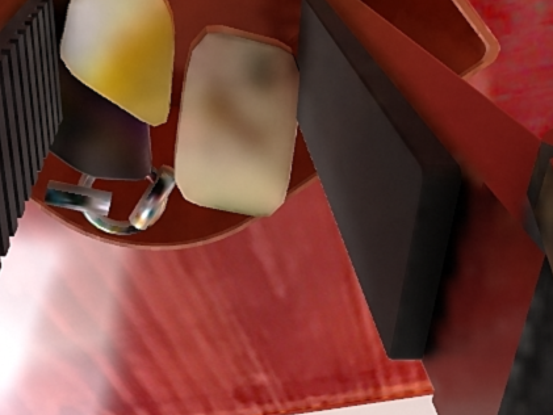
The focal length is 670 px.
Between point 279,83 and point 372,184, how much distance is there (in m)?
0.046

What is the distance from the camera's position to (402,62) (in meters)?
0.075

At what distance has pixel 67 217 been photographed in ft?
0.482

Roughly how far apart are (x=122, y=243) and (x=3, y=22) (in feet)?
0.250

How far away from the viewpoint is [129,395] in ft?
0.973

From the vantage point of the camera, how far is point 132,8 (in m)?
0.098

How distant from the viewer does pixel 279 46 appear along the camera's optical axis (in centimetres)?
10.7

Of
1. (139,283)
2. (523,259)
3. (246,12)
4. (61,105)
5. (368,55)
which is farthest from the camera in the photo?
(139,283)

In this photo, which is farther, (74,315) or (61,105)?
(74,315)

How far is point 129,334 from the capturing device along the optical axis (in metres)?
0.269

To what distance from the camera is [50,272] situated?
0.800ft

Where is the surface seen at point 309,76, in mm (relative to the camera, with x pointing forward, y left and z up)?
(102, -5, 20)

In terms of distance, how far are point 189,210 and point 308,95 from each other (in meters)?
0.066

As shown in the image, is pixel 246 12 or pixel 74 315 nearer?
pixel 246 12

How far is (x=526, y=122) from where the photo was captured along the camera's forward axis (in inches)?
8.47

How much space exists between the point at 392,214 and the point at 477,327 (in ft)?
0.045

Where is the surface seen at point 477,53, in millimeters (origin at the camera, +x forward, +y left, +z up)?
(130, -38, 29)
